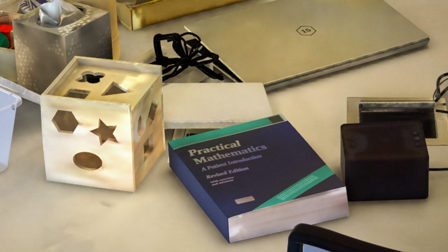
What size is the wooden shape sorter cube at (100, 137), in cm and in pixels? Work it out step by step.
Physical size ≈ 19.7 cm
Opposite edges: (95, 187), (109, 59)
Size in pixels = √((109 − 95)² + (187 − 59)²) = 129 px
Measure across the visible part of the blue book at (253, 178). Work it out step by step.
Physical size ≈ 19.6 cm
Opposite edges: (191, 194), (324, 162)
Size in pixels = √((324 − 191)² + (194 − 162)²) = 137 px
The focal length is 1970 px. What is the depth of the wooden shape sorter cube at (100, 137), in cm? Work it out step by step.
Distance from the camera = focal length × physical size ÷ size in pixels = 1970 × 19.7 ÷ 129 = 300.8 cm
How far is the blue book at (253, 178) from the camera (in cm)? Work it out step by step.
Distance from the camera = focal length × physical size ÷ size in pixels = 1970 × 19.6 ÷ 137 = 281.8 cm
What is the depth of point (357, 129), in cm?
286.4
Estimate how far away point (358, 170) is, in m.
2.786
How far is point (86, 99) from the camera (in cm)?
282.8
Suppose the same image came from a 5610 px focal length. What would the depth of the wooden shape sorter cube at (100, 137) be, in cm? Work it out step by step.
Distance from the camera = focal length × physical size ÷ size in pixels = 5610 × 19.7 ÷ 129 = 856.7 cm
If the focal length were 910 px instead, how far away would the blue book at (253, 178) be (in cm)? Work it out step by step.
Distance from the camera = focal length × physical size ÷ size in pixels = 910 × 19.6 ÷ 137 = 130.2 cm
